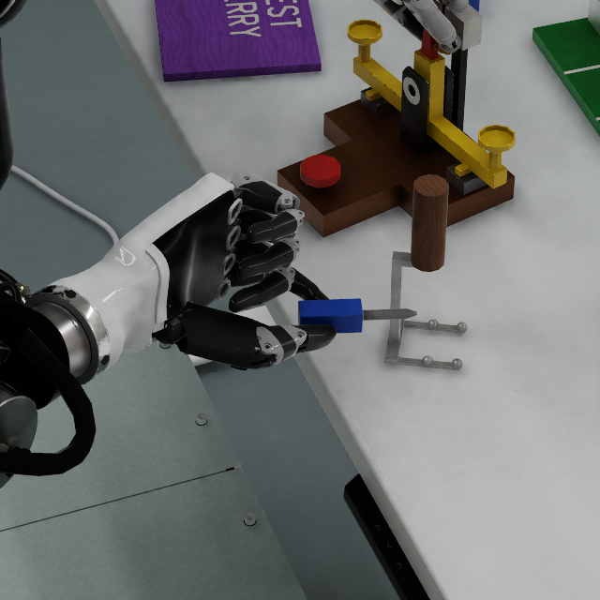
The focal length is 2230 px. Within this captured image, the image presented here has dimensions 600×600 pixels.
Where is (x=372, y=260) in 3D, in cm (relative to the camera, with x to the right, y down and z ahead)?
(4.7, -2.6, 143.3)

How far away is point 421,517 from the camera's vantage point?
1.266 meters

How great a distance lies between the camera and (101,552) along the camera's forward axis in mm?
1709

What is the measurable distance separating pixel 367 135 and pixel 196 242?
0.294 meters

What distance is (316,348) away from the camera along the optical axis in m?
1.280

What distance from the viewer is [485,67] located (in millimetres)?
1589

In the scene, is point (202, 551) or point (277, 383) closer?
point (202, 551)

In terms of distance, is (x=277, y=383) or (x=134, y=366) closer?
(x=134, y=366)

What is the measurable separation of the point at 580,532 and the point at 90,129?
4.933 ft

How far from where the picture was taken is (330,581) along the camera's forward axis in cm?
213.7

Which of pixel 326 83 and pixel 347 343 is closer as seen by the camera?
pixel 347 343

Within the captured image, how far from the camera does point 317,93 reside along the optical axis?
1566 millimetres

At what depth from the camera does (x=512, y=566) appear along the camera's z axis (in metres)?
1.239

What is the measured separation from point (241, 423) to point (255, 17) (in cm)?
75.3

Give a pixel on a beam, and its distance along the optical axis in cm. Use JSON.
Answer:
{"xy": [487, 172], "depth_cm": 142.9}

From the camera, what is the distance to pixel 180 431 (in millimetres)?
1805

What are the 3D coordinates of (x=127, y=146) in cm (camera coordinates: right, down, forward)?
(-20.4, -18.2, 264.1)

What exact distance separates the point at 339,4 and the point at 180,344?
47.5 centimetres
